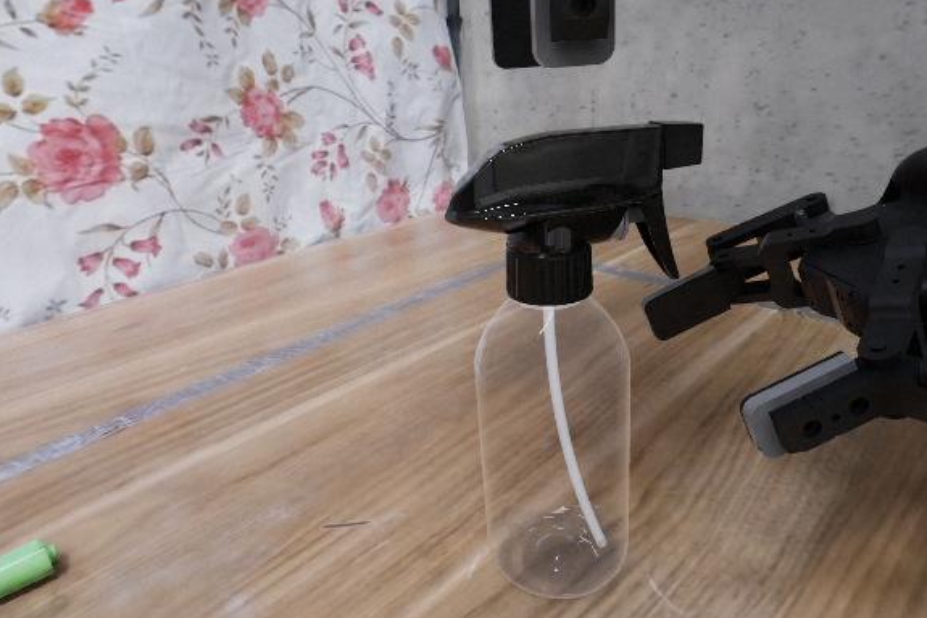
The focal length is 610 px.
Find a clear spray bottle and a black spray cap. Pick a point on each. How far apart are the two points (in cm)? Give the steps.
Clear spray bottle: at (576, 386), depth ≈ 20.9 cm
Black spray cap: at (594, 184), depth ≈ 20.9 cm
Offset in the image plane ≈ 6.9 cm
Depth offset = 20.9 - 20.9 = 0.0 cm
Total distance = sqrt(offset in the image plane^2 + depth offset^2) = sqrt(6.9^2 + 0.0^2) = 6.9 cm
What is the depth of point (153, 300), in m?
0.616
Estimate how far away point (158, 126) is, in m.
0.632
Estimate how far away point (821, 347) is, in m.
0.432
